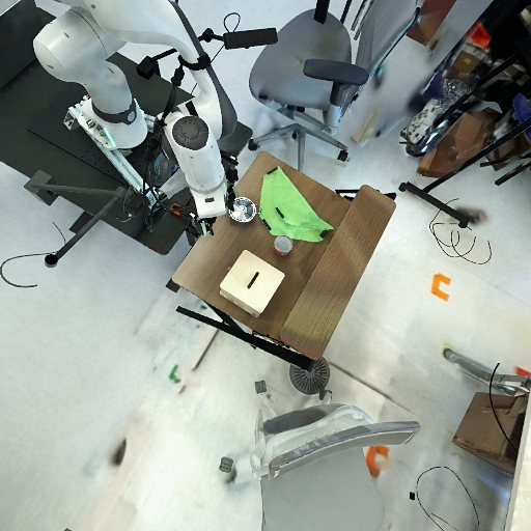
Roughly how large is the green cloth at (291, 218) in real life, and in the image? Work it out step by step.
Actual span ≈ 28.4 cm
Edges: (262, 186), (311, 241)
Apparent span = √((311 − 262)² + (241 − 186)²) = 74 px
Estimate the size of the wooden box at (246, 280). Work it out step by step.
Actual span ≈ 17.5 cm
Edges: (227, 268), (271, 296)
Apparent span = √((271 − 227)² + (296 − 268)²) = 52 px
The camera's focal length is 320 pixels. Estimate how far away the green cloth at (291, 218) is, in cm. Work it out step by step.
Distance = focal length × actual span / apparent span = 320 × 28.4 / 74 = 122.8 cm
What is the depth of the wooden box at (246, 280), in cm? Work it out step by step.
Distance = focal length × actual span / apparent span = 320 × 17.5 / 52 = 107.7 cm
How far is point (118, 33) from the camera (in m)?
0.52
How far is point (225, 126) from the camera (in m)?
0.69
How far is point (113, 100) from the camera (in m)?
0.89
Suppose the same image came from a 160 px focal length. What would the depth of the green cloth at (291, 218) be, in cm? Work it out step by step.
Distance = focal length × actual span / apparent span = 160 × 28.4 / 74 = 61.4 cm
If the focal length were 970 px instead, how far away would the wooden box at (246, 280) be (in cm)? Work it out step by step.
Distance = focal length × actual span / apparent span = 970 × 17.5 / 52 = 326.4 cm
